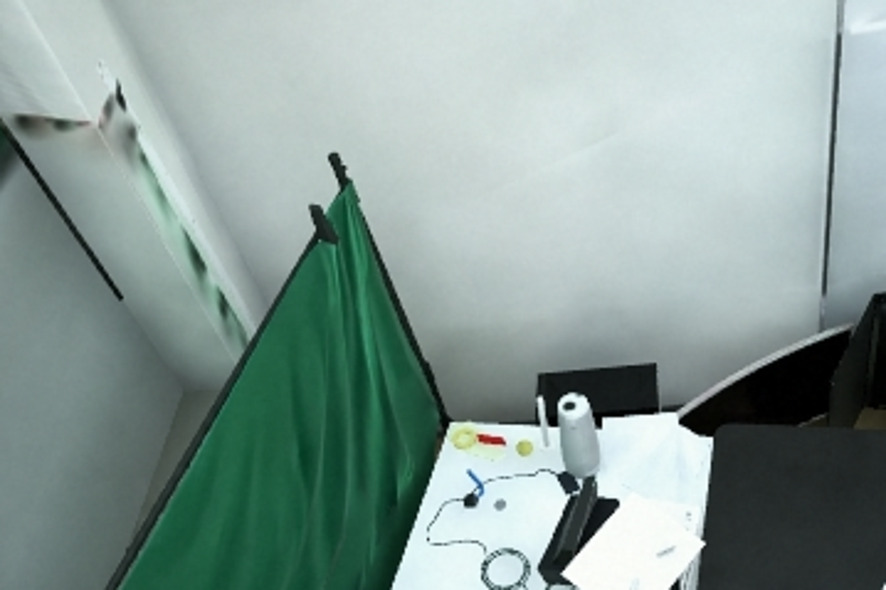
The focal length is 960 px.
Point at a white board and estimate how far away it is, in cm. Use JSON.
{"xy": [633, 573], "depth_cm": 221.0}
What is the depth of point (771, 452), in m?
2.605
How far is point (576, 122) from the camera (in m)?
2.768
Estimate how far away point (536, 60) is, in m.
2.624
